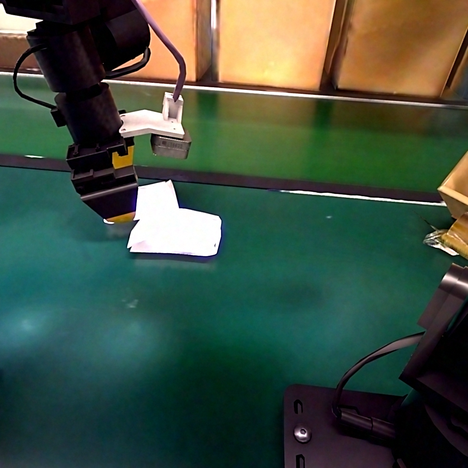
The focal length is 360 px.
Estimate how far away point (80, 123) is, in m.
0.36
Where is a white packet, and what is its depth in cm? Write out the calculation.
Pixel: (188, 238)
Edge pixels: (133, 229), (220, 233)
Apparent span = sqrt((220 - 133)^2 + (233 - 229)^2) = 87 px
True span ≈ 10.0 cm
Depth = focal length * true span / apparent span = 360 * 10.0 / 87 = 41.4 cm
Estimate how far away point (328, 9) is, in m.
0.81
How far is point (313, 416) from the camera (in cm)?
24.5
